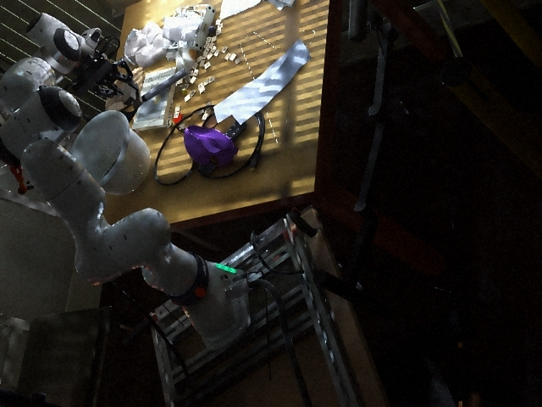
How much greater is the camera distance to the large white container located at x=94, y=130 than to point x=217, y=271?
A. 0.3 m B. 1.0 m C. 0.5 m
C.
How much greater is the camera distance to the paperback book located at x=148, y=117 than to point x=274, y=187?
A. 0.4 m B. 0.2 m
A.
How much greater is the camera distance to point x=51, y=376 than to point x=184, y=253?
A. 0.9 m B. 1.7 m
A.
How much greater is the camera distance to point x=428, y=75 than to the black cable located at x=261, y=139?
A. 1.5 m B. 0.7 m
B.
